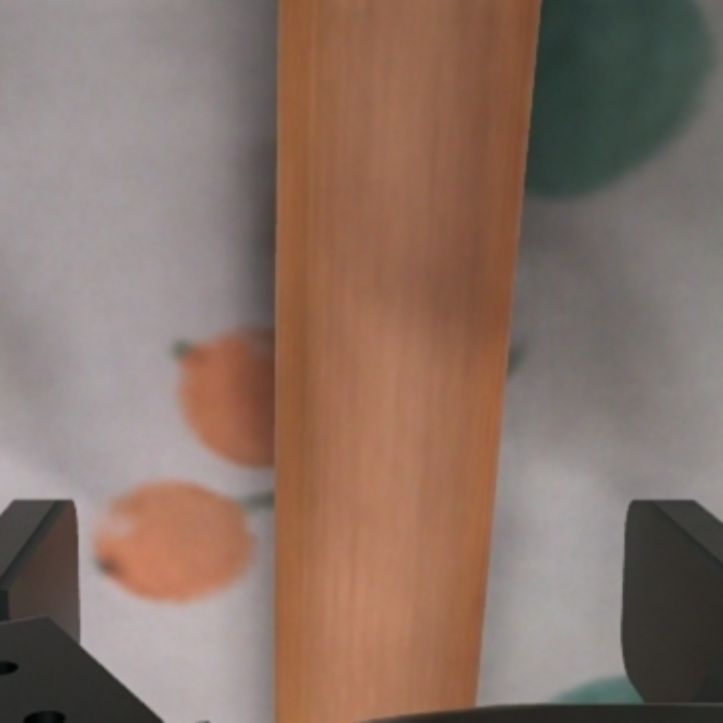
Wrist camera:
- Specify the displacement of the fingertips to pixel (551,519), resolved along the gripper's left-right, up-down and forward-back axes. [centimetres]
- 2.8 centimeters right / 0.1 centimeters up / 2.3 centimeters forward
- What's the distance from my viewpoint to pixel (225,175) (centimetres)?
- About 15.6 centimeters
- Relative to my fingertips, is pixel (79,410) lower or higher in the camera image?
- Higher
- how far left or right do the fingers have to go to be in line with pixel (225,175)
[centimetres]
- 1.5 centimeters left
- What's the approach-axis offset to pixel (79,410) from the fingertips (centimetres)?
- About 1.7 centimeters
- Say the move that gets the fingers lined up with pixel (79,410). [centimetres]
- 3.5 centimeters left / 1.8 centimeters up
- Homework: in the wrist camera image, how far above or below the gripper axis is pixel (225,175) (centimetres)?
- 4.8 centimeters up
